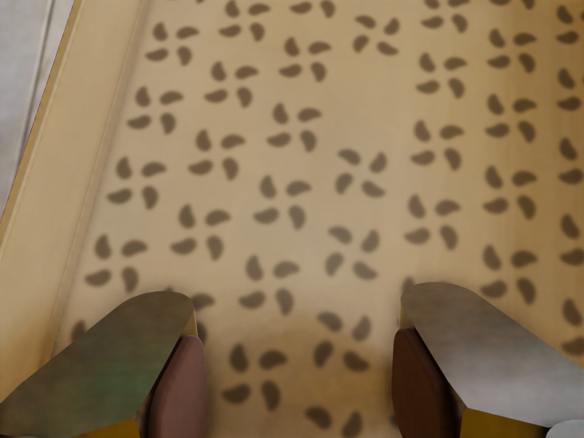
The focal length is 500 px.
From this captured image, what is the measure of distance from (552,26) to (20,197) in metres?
0.189

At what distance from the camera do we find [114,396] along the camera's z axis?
0.100 meters

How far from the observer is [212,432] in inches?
5.75

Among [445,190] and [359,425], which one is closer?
[359,425]

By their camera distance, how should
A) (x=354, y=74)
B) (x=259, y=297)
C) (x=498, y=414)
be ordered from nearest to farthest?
(x=498, y=414) < (x=259, y=297) < (x=354, y=74)

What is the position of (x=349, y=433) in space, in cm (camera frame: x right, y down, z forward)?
(1.7, 6.2, 14.5)

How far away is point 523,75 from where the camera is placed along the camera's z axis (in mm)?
181

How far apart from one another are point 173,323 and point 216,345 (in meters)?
0.034

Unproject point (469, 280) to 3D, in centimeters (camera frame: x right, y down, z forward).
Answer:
(5.6, 1.9, 15.9)

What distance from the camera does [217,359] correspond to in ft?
0.499

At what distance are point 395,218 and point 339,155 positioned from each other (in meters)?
0.029

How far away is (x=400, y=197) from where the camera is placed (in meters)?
0.167

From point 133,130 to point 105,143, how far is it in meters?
0.010

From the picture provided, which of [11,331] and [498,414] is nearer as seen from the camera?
[498,414]

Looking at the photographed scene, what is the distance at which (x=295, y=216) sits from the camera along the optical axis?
16.6 centimetres

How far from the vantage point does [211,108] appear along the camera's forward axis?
17.8 cm

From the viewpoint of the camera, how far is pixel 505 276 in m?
0.159

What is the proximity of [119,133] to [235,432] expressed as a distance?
4.16 inches

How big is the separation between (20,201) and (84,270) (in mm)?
34

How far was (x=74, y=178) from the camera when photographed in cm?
15.9

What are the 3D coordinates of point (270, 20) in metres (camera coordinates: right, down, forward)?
(-0.008, -0.074, 0.189)

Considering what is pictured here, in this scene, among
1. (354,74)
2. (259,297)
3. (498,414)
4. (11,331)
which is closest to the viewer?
(498,414)

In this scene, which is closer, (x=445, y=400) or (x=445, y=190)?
(x=445, y=400)
